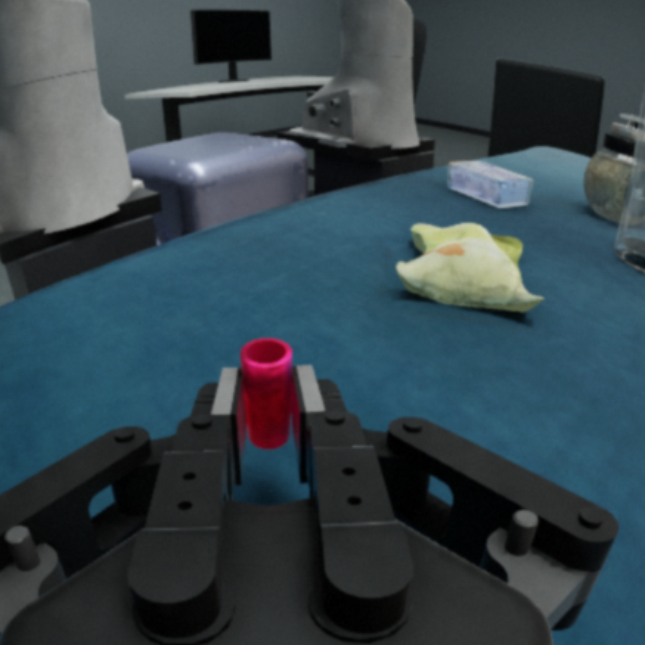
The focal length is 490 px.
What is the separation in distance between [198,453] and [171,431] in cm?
11.8

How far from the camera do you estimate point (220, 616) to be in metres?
0.057

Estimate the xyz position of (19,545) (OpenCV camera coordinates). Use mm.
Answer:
(-52, 39, 67)

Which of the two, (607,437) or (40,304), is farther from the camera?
(40,304)

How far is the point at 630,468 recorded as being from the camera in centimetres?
18.3

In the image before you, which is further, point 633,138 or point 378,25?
point 378,25

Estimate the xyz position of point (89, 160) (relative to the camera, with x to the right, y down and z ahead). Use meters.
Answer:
(-0.210, -0.154, 0.394)

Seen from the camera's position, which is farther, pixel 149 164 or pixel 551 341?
pixel 149 164

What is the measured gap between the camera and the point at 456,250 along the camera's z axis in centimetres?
29.6

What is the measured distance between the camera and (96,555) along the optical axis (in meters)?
0.089

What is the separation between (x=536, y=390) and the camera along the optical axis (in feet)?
0.755

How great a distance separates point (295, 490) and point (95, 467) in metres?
0.097

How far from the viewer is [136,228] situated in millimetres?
446

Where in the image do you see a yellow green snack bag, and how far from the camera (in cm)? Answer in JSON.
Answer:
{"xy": [480, 254], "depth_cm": 29.0}

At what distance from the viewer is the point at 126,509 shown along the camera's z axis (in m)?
0.104

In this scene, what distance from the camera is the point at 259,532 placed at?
0.077 metres

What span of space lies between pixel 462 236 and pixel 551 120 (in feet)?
4.772

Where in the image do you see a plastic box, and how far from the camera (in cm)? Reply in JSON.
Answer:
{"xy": [498, 185], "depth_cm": 48.3}

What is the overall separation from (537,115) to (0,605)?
5.853 ft
